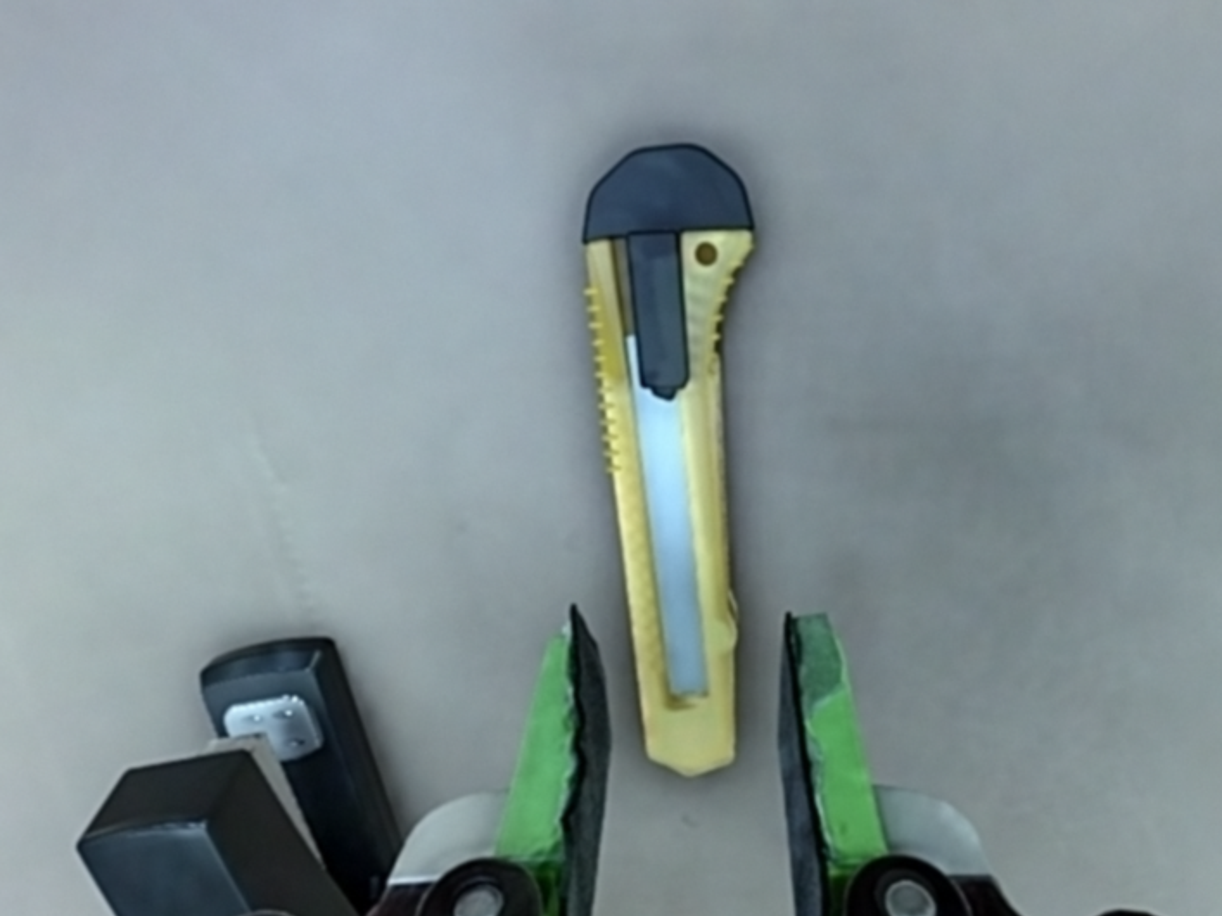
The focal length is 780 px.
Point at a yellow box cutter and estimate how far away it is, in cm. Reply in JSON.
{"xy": [673, 524], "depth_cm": 18.0}
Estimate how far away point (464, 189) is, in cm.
17.1
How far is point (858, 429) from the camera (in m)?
0.184
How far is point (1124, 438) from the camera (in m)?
0.184
